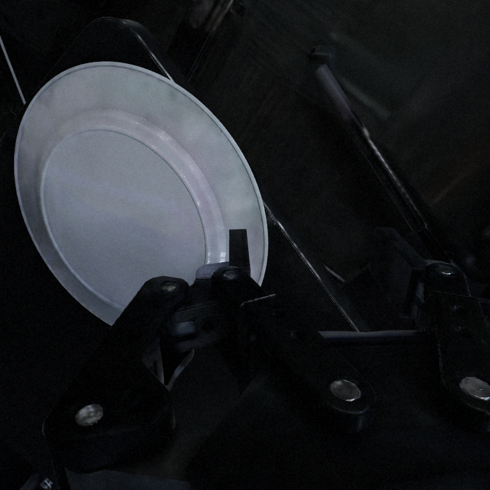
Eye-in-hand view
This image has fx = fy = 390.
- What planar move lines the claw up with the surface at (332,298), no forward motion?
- 2.4 cm right; 5.1 cm down
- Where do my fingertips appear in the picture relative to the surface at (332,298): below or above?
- above
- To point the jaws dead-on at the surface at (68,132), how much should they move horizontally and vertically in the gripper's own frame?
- 12.8 cm left; 3.6 cm up
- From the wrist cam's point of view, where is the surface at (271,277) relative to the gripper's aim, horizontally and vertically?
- 1.0 cm left; 4.5 cm down
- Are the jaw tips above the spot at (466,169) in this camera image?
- no
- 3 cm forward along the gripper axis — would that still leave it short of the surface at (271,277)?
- yes
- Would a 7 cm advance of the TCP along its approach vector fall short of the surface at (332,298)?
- no
